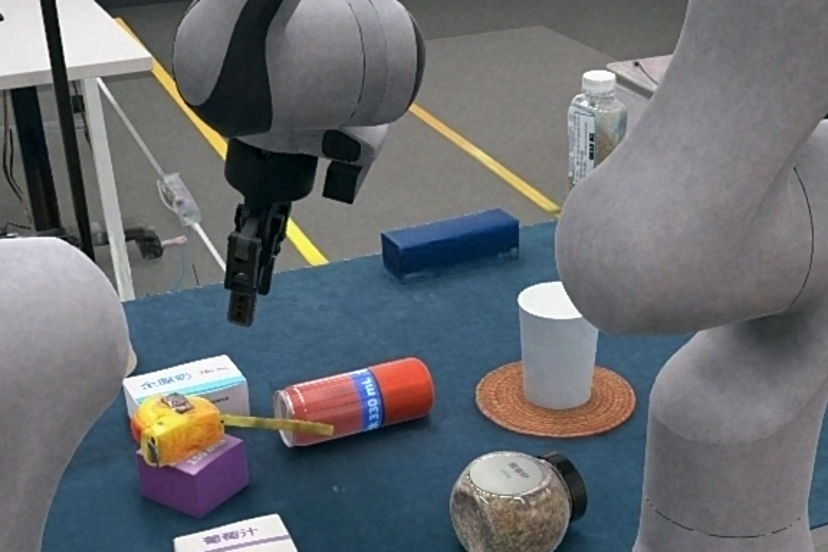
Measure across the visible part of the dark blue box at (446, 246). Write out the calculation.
Physical size ~ 16.9 cm
Opposite edges: (382, 260), (518, 232)
Size in the image = sqrt((518 - 382)**2 + (260 - 232)**2) = 139 px
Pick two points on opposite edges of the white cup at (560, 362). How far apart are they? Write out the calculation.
Physical size ~ 12.4 cm
Opposite edges: (556, 283), (563, 409)
Size in the image = sqrt((563 - 556)**2 + (409 - 283)**2) = 126 px
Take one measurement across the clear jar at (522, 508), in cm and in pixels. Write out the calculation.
Physical size ~ 9.9 cm
Opposite edges: (450, 508), (571, 508)
Size in the image = 571 - 450 = 121 px
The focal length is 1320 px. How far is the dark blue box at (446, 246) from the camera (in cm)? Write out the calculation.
Depth = focal length * physical size / size in the image = 1320 * 16.9 / 139 = 160.5 cm
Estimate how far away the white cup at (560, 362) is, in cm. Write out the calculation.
Depth = focal length * physical size / size in the image = 1320 * 12.4 / 126 = 129.9 cm
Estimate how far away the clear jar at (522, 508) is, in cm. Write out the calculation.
Depth = focal length * physical size / size in the image = 1320 * 9.9 / 121 = 108.0 cm
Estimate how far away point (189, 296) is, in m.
1.526
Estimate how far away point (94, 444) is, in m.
1.241
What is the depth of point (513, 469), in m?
1.066
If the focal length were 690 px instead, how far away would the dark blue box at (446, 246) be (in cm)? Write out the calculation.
Depth = focal length * physical size / size in the image = 690 * 16.9 / 139 = 83.9 cm
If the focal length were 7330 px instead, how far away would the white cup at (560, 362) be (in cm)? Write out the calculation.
Depth = focal length * physical size / size in the image = 7330 * 12.4 / 126 = 721.4 cm
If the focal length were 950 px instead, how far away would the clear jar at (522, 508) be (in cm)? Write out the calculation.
Depth = focal length * physical size / size in the image = 950 * 9.9 / 121 = 77.7 cm
